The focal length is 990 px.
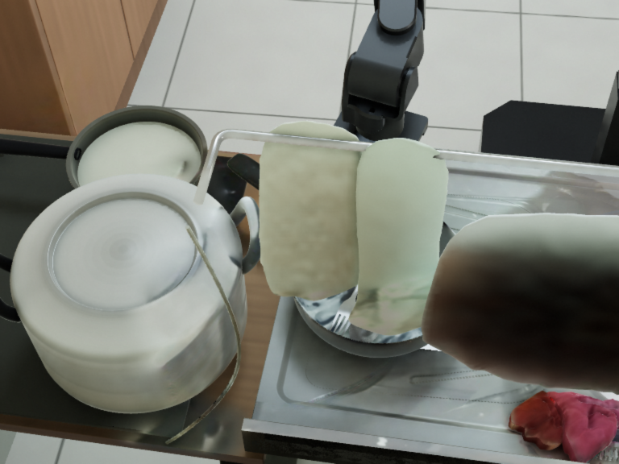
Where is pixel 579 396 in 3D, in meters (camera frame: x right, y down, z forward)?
(0.329, 0.201, 1.203)

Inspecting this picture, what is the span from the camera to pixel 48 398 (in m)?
1.275

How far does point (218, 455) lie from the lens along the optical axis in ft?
4.046

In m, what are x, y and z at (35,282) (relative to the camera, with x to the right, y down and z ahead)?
(-0.321, 0.059, 1.157)

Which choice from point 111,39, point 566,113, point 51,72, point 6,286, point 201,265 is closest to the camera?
point 201,265

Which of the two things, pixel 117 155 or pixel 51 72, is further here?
pixel 51 72

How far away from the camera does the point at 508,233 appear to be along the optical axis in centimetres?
83.0

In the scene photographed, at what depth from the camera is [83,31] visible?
2356mm

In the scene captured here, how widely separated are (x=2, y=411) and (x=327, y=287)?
1.609 feet

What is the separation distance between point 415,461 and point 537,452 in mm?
147

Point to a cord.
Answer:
(223, 293)

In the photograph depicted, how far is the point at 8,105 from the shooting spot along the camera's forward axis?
230.4 centimetres

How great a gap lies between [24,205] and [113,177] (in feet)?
0.904

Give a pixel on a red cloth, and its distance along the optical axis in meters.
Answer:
[573,426], 1.170 meters

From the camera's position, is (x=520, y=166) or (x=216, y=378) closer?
(x=520, y=166)

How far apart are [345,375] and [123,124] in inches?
20.45

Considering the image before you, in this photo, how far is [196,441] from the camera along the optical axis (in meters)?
1.240

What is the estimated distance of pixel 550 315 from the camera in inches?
35.91

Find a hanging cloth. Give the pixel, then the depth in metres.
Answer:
(411,203), 0.915 metres

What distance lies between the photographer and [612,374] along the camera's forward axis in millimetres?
977
